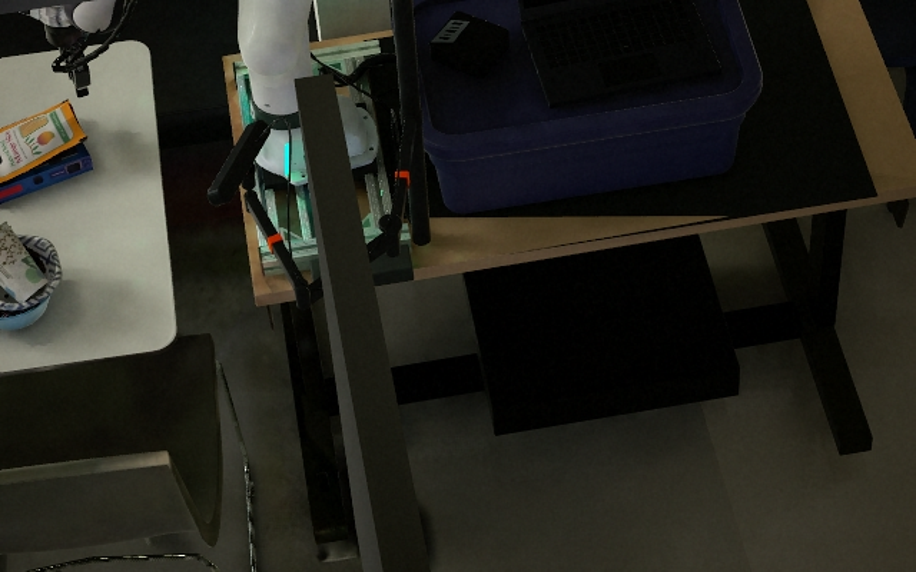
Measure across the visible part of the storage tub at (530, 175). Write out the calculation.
Actual span ≈ 52.5 cm
Edges: (439, 182), (736, 140)
Apparent span = √((736 - 439)² + (182 - 140)²) = 300 px
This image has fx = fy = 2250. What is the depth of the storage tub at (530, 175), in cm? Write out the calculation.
Depth = focal length × actual span / apparent span = 2250 × 52.5 / 300 = 393.8 cm
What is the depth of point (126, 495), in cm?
371.0
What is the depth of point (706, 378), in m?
4.478
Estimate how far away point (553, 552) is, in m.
4.405
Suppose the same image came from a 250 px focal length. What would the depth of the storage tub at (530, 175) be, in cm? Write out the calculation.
Depth = focal length × actual span / apparent span = 250 × 52.5 / 300 = 43.8 cm
